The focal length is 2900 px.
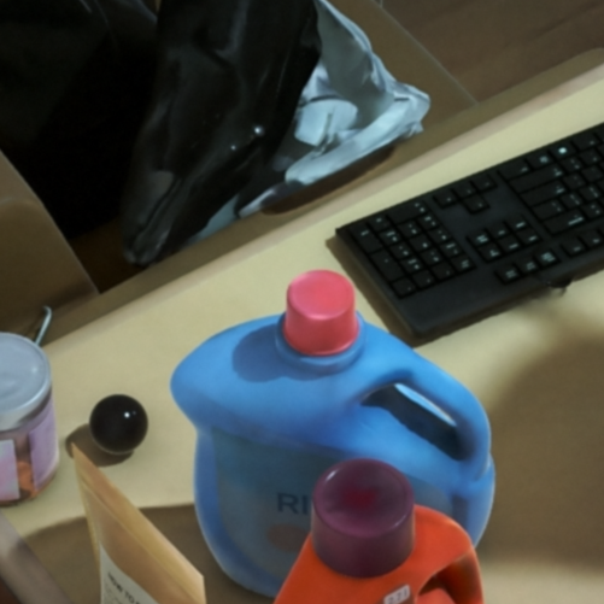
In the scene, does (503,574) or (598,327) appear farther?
(598,327)

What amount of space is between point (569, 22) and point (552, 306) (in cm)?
144.4

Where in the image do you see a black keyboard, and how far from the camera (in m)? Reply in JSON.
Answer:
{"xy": [514, 248], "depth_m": 2.484}

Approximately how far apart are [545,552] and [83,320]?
0.501 metres

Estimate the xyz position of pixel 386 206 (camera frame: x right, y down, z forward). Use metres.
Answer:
(0.074, -0.084, 2.553)

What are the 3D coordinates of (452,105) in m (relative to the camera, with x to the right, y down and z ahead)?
(0.159, -0.207, 3.058)

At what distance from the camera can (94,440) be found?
234.9 centimetres

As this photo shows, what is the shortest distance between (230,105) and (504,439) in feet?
1.395

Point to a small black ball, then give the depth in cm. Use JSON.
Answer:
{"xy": [110, 427], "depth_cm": 233.3}

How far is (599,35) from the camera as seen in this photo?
3840mm

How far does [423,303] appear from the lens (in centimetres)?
244.5

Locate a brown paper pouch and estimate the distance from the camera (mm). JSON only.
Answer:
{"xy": [162, 586], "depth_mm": 2073}

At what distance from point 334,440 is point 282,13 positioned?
0.621 m

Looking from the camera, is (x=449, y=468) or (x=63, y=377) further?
(x=63, y=377)

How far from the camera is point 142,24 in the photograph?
9.443 ft

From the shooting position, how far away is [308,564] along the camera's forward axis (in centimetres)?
200.2

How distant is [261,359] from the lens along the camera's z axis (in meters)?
2.108

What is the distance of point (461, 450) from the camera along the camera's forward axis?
2.187 meters

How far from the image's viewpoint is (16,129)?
2.809m

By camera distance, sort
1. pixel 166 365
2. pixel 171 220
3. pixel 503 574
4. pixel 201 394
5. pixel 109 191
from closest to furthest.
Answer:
1. pixel 201 394
2. pixel 503 574
3. pixel 166 365
4. pixel 171 220
5. pixel 109 191
